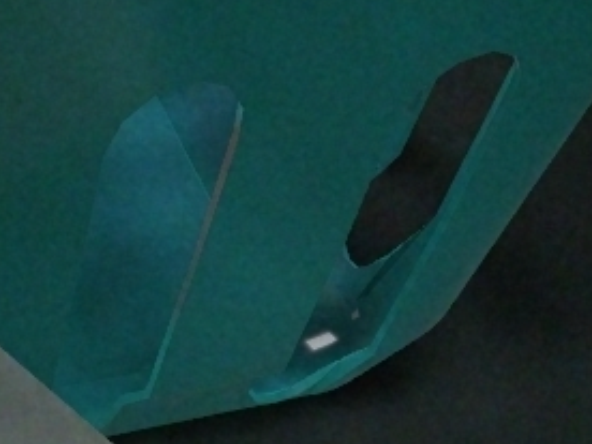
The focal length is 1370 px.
Prompt: How far off is the spot at pixel <258, 185> from whoever took this picture?
Response: 14.4 centimeters

Prompt: Work out how far the spot at pixel <7, 110> is from the camera's viewpoint.
Response: 12.0 centimeters

Prompt: From this vantage point, how far off is the spot at pixel <327, 13>?
Response: 12.4 centimeters

Prompt: Ranking the spot at pixel <475, 86> and the spot at pixel <590, 354> by distance from the camera, which comes out farther?
Response: the spot at pixel <475, 86>

Prompt: Depth check: is the spot at pixel <187, 56> in front of the spot at pixel <560, 297> from the camera's point of view?
Response: yes

